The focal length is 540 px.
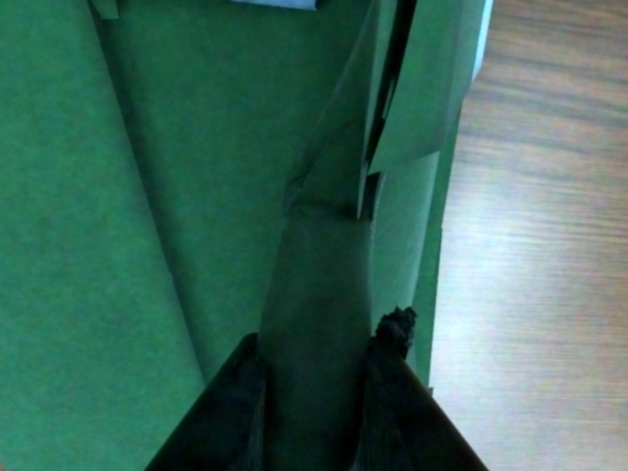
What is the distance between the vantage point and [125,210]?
133 millimetres

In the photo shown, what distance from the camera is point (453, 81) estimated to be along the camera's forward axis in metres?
0.06

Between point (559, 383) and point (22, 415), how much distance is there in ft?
0.64

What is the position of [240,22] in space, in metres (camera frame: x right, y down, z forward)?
(-0.016, -0.046, 0.115)

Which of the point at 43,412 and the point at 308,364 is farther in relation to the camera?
the point at 43,412

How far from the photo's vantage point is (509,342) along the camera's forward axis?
0.20 meters

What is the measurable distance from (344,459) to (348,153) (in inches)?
1.36

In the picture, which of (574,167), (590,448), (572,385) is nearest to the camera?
(574,167)

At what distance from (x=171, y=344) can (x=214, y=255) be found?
0.03 meters

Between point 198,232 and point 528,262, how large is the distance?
105 millimetres

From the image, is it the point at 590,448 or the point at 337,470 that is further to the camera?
the point at 590,448

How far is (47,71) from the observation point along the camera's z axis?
4.38 inches

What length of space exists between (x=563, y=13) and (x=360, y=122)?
0.10 m

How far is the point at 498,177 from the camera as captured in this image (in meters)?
0.16

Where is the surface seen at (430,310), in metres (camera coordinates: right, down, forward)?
(0.037, 0.024, 0.177)

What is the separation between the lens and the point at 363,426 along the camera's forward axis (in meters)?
0.06

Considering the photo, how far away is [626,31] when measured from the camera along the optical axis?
135 mm

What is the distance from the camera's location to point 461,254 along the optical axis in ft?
0.56

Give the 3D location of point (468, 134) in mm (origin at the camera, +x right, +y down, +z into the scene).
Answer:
(41, -27, 146)

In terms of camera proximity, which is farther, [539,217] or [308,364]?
[539,217]

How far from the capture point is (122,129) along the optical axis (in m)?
0.12

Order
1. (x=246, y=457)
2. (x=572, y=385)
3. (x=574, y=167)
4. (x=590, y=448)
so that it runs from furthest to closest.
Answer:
1. (x=590, y=448)
2. (x=572, y=385)
3. (x=574, y=167)
4. (x=246, y=457)

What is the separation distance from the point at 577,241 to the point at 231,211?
0.11m
